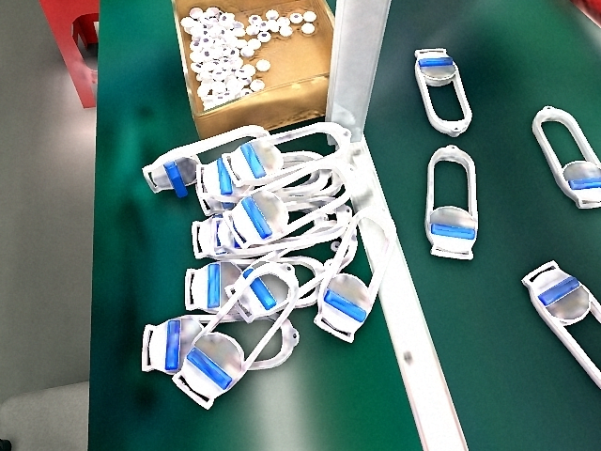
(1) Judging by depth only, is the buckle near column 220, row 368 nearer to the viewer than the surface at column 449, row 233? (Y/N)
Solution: Y.
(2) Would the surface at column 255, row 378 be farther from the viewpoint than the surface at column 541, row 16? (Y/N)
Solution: N.
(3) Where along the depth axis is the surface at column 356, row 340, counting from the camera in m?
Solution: 0.443
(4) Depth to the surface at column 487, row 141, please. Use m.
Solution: 0.564
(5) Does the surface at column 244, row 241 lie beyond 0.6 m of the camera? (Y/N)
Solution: N.
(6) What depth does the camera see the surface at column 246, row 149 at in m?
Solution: 0.483
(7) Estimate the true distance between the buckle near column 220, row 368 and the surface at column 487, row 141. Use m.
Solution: 0.429
